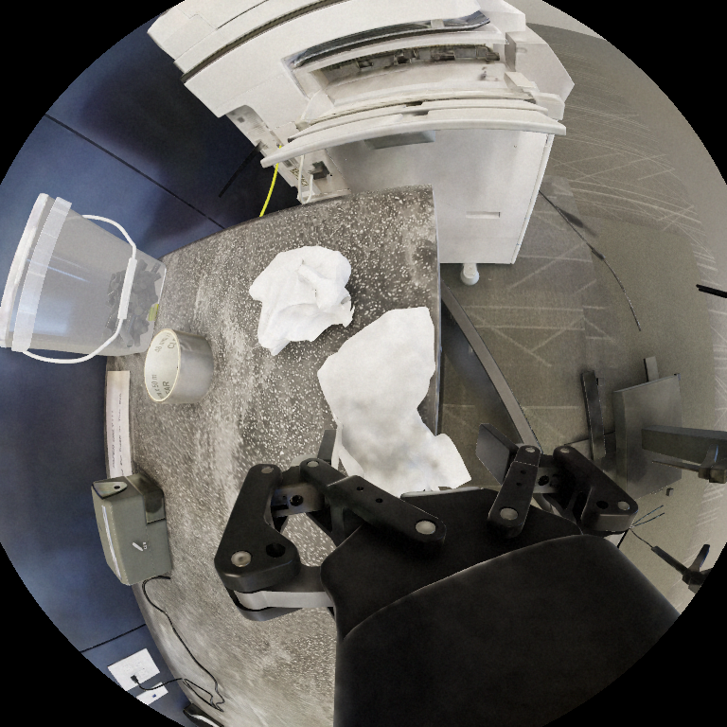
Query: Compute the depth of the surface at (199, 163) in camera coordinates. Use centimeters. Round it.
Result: about 56 cm
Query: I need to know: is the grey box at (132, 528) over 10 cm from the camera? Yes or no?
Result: yes
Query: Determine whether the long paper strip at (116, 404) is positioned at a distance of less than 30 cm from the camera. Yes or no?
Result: no
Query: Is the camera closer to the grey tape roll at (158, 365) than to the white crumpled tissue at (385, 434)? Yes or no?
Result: no
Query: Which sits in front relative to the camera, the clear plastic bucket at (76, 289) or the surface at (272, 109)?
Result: the clear plastic bucket at (76, 289)
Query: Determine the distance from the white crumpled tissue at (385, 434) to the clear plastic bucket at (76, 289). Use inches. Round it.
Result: about 15 in
